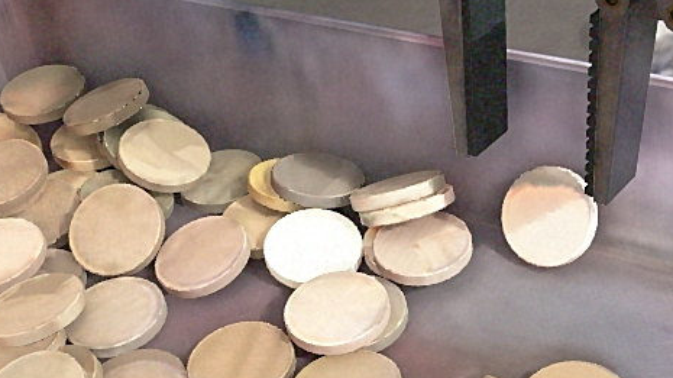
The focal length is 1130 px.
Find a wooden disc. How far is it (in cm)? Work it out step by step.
Position in the image: (544, 197)
Edges: (549, 166), (549, 266)
Apparent size = 266 - 166 = 100 px
Real size ≈ 3.4 cm
Depth = focal length × real size / apparent size = 1130 × 3.4 / 100 = 38.4 cm
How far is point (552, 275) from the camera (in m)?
0.39
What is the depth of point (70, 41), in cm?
47.3
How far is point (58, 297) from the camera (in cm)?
38.0
